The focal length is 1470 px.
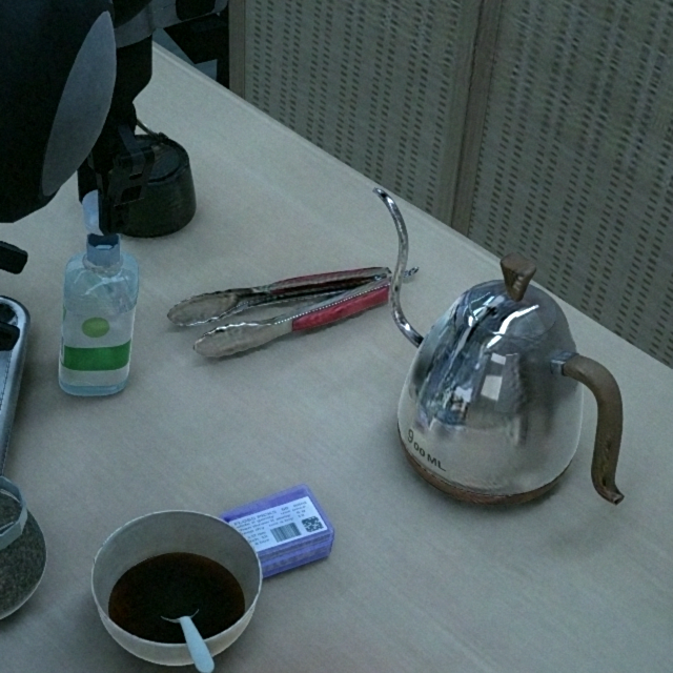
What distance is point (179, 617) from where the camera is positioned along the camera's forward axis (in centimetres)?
103.1

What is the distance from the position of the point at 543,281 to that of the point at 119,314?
1.077 metres

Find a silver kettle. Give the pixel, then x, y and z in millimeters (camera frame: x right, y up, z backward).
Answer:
(492, 448), at (118, -85, -1109)

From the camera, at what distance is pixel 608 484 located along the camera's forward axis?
110.4 centimetres

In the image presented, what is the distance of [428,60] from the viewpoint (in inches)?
82.56

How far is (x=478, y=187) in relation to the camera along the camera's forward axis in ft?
7.023

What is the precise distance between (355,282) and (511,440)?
0.292 metres

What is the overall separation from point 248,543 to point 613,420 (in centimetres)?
27.9

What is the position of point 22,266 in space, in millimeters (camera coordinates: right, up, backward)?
(-260, 58, -1213)

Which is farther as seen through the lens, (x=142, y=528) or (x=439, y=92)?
(x=439, y=92)

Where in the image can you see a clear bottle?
(95, 314)

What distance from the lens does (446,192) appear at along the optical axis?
2198 millimetres

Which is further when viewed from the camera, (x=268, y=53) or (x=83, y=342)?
(x=268, y=53)

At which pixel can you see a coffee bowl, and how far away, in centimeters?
(210, 562), 107.0 centimeters

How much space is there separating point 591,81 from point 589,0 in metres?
0.108

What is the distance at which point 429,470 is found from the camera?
114.9 centimetres

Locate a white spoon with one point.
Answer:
[197, 649]

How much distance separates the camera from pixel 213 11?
1.014 metres

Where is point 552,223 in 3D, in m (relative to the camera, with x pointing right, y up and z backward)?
(0.303, 0.159, -2.055)

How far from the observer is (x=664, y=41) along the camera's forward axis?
5.804 feet

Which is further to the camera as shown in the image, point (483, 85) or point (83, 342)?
point (483, 85)
